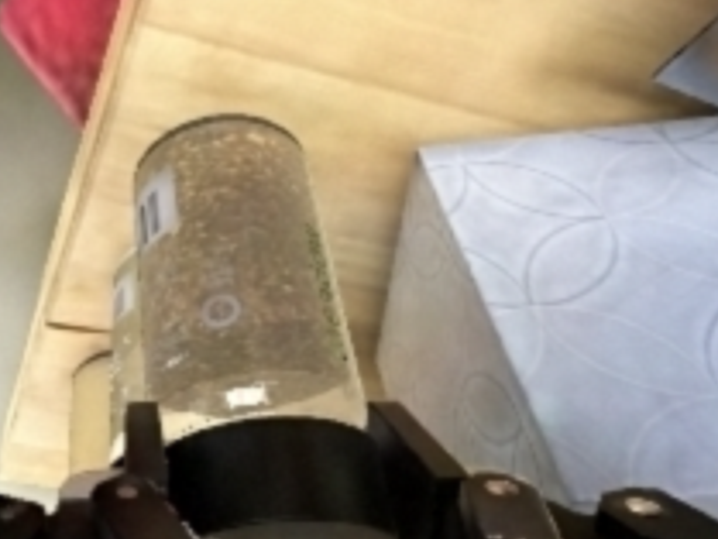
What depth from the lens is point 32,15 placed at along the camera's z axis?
12.60 inches

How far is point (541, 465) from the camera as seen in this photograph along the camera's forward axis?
20.4 centimetres

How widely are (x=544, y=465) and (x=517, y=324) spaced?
4.0 cm

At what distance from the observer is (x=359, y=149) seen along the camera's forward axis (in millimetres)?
275

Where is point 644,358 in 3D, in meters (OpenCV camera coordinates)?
(0.064, 0.023, 0.223)

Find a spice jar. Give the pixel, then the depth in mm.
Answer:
[245, 214], 176 mm

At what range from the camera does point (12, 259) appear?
0.499 meters

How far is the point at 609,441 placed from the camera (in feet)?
0.666

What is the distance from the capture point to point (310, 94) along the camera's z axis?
0.837ft

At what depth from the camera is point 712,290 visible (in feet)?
0.795

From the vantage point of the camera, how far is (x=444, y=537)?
14.0 cm

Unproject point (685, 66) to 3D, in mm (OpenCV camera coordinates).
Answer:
(68, -46, 215)
